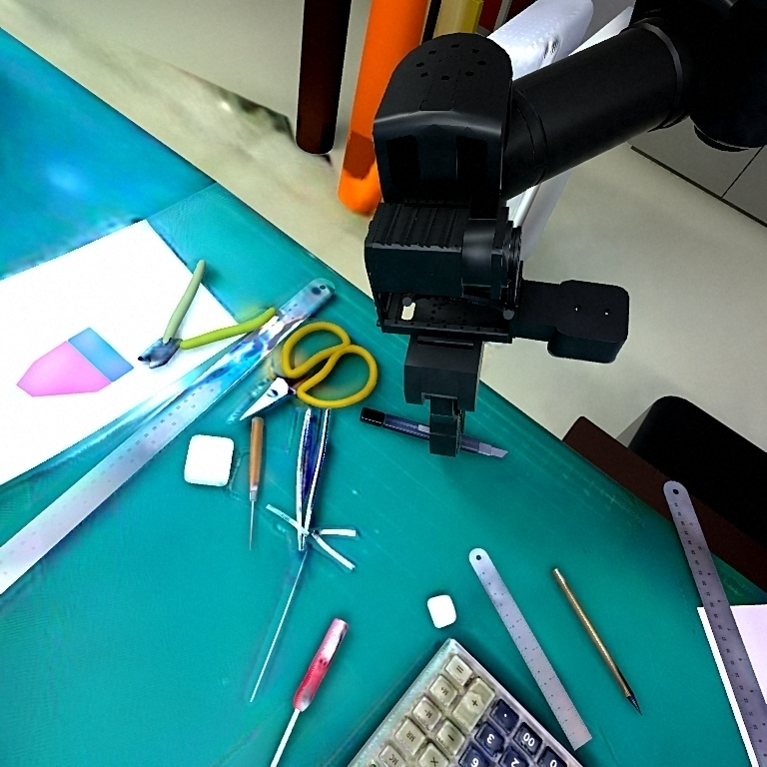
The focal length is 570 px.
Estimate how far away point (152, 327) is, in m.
0.610
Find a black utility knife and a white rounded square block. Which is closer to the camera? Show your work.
Black utility knife: at (424, 430), depth ≈ 58.6 cm
White rounded square block: at (201, 465), depth ≈ 52.3 cm
Depths: 52.3 < 58.6
Closer: white rounded square block
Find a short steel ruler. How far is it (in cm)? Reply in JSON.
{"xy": [518, 626], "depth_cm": 50.3}
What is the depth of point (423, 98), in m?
0.337
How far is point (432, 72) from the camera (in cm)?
35.3
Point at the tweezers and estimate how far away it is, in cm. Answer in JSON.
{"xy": [312, 464], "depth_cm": 55.2}
